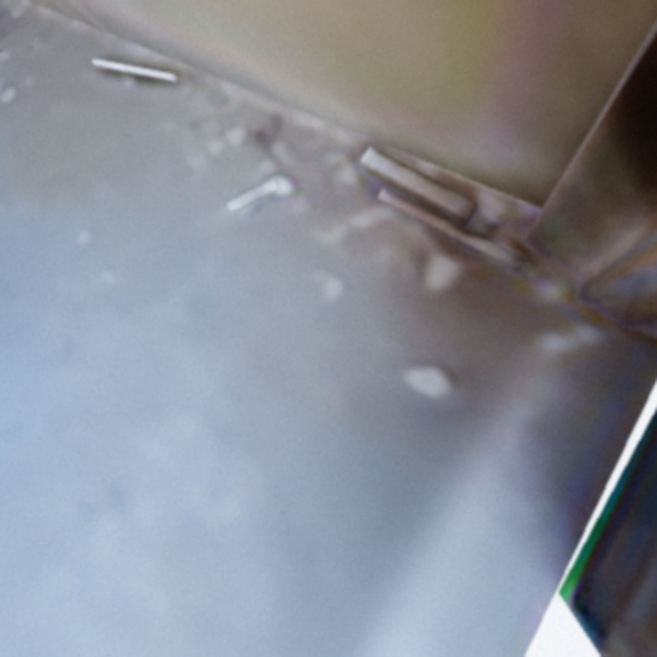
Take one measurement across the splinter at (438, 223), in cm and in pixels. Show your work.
Physical size ≈ 12.3 cm
Endpoints: (380, 194), (523, 266)
Size in the image = √((523 − 380)² + (266 − 194)²) = 160 px
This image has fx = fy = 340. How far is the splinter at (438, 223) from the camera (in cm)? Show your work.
Depth = focal length × physical size / size in the image = 340 × 12.3 / 160 = 26.1 cm
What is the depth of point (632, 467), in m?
0.239
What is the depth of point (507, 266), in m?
0.254
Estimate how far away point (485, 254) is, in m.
0.257
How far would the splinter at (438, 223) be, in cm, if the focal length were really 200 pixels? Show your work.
Depth = focal length × physical size / size in the image = 200 × 12.3 / 160 = 15.4 cm
